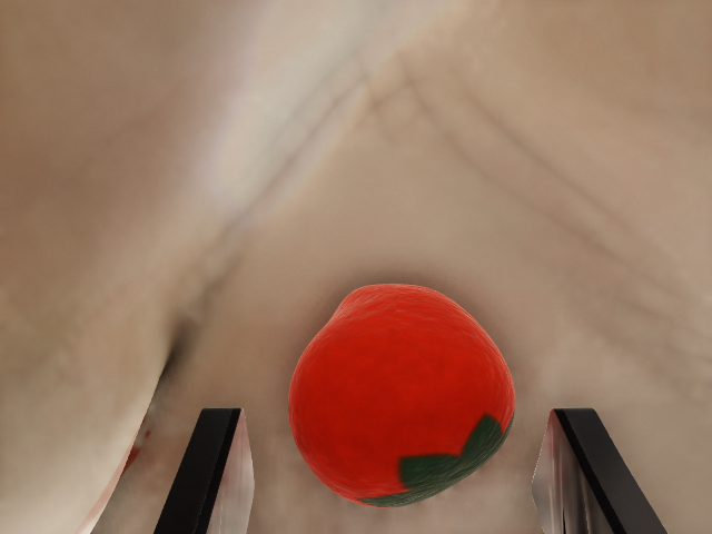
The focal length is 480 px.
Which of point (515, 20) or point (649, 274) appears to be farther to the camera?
point (649, 274)

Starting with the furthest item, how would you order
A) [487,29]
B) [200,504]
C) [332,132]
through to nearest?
[332,132]
[487,29]
[200,504]

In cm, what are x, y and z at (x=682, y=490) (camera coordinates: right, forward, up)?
(7.6, 11.3, -5.2)

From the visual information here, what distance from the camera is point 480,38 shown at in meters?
0.088

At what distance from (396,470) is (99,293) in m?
0.052

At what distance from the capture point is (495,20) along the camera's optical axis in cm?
8.3

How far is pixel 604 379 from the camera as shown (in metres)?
0.114

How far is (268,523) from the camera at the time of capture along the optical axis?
0.373 feet

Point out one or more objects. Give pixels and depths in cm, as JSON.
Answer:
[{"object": "toy strawberry", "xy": [417, 386], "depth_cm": 7.0}]

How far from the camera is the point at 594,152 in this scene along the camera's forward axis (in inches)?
3.73

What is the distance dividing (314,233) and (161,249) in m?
0.036

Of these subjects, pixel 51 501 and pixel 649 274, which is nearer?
pixel 51 501

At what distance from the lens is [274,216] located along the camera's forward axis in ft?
0.375

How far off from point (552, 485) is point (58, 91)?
0.290 ft

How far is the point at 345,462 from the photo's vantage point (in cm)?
7.2

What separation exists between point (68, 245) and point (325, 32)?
5.5 centimetres

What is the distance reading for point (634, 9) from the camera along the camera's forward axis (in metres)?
0.069

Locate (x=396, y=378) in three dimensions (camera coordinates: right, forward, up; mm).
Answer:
(6, 70, -16)
